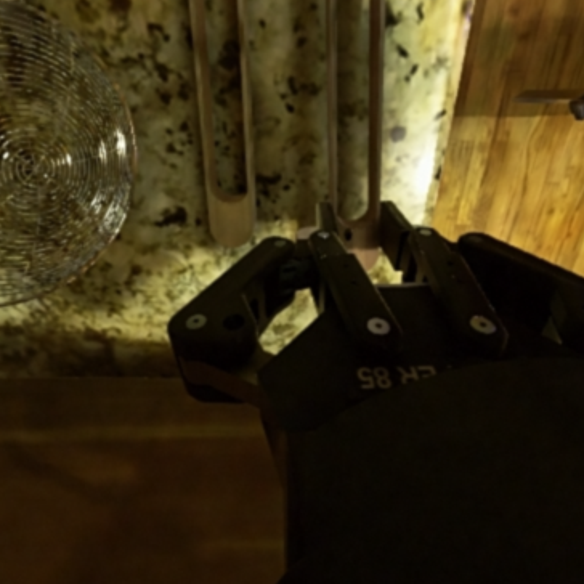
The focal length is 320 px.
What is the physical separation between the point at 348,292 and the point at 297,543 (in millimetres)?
53

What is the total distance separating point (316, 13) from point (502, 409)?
0.18 m

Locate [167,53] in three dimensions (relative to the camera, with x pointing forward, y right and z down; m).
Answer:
(0.143, -0.063, -0.124)

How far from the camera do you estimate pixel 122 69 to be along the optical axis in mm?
147

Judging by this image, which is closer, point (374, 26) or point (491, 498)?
point (491, 498)

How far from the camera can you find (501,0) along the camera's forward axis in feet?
2.45

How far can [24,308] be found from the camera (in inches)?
8.87

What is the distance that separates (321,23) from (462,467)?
0.18 meters

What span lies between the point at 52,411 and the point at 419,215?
25.4 centimetres

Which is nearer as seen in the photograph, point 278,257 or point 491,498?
point 491,498

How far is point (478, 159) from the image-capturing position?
0.99m

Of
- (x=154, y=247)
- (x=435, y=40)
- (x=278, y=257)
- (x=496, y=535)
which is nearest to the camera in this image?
(x=496, y=535)

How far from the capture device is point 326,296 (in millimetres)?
108

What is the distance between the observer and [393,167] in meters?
0.17

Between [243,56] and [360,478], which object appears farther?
[243,56]

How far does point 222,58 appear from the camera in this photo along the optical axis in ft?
0.47

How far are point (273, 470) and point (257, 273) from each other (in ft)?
0.41

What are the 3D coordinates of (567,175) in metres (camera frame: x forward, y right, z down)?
(1.018, 0.969, -0.429)

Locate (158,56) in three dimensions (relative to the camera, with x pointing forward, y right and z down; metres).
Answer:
(0.144, -0.068, -0.123)

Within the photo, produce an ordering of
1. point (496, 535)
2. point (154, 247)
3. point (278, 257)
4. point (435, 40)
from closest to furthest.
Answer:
point (496, 535), point (278, 257), point (435, 40), point (154, 247)

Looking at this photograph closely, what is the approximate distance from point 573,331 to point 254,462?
6.20 inches

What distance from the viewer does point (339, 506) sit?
0.141ft

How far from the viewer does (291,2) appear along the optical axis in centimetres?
13.1
